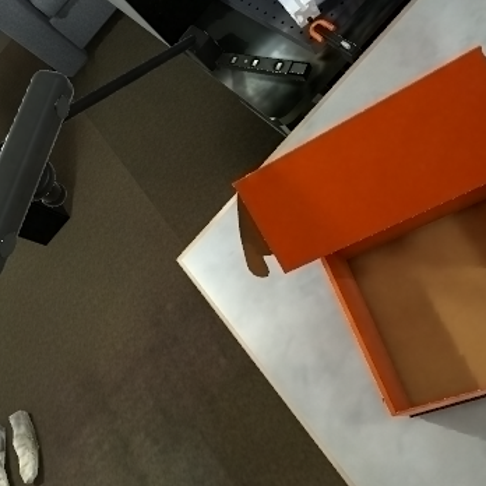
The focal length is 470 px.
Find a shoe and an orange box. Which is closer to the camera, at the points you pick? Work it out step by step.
Shoe: at (27, 467), depth ≈ 166.8 cm
Orange box: at (448, 310), depth ≈ 54.0 cm
Comparison: 54.0 < 166.8
Closer: orange box
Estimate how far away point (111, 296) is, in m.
1.832
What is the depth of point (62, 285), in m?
2.006
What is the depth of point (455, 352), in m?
0.522
